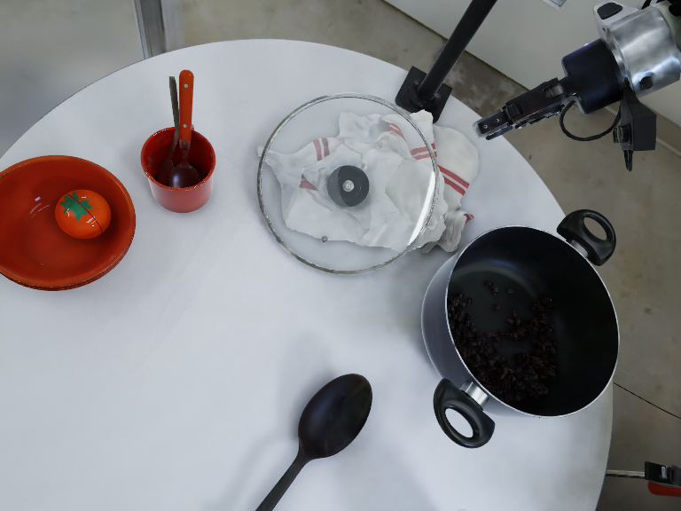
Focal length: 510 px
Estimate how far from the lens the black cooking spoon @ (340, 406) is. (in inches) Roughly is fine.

25 in

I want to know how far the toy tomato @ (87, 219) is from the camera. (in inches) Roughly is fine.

23 in

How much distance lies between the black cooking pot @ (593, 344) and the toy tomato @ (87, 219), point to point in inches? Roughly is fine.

26 in

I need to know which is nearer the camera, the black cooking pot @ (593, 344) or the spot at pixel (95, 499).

the spot at pixel (95, 499)

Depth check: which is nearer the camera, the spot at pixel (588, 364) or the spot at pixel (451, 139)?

the spot at pixel (588, 364)

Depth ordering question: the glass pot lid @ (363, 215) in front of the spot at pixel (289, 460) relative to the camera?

no

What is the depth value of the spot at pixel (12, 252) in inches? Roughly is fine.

23 in

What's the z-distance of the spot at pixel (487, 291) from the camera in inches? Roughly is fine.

30 in

